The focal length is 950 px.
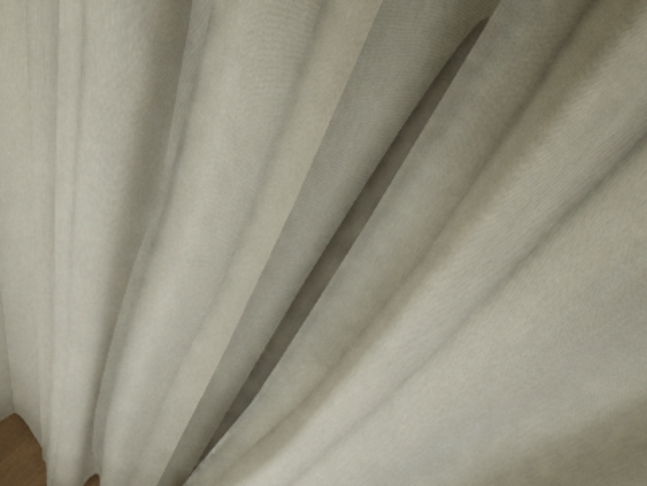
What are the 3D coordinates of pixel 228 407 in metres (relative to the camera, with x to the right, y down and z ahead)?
(-0.165, 0.285, 1.626)

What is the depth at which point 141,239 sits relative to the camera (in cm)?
121.0

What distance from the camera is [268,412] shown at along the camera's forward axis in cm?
128.8

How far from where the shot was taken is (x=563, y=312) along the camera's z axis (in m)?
0.64

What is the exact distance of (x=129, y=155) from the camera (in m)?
0.94

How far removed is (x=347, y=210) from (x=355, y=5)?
0.37 meters

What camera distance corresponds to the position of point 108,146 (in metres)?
0.91

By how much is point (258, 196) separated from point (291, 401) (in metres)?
0.38

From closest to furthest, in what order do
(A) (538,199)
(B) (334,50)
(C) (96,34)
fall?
(A) (538,199) → (B) (334,50) → (C) (96,34)

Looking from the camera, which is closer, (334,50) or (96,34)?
(334,50)

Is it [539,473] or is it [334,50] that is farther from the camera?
[539,473]

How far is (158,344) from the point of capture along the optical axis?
133.3 cm

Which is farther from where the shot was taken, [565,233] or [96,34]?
[96,34]

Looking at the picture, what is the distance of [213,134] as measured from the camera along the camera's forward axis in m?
0.83

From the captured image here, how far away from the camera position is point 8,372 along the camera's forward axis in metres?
2.11

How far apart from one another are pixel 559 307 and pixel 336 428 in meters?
0.36

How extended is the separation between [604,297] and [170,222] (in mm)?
575

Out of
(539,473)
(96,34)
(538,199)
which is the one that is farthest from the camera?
(539,473)

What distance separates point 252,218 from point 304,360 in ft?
0.76

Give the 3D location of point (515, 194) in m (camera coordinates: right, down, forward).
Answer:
(0.110, -0.027, 0.554)

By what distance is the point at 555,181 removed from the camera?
0.53 meters

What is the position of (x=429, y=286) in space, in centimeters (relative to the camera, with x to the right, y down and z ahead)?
(7.4, 3.1, 66.6)

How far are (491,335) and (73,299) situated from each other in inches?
28.47
